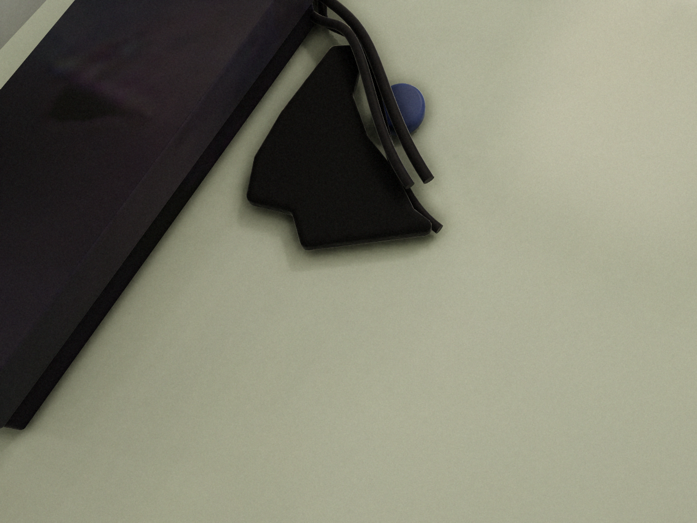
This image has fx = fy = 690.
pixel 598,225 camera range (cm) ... 38
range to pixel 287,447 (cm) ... 36
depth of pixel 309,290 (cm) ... 38
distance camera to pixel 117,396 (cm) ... 38
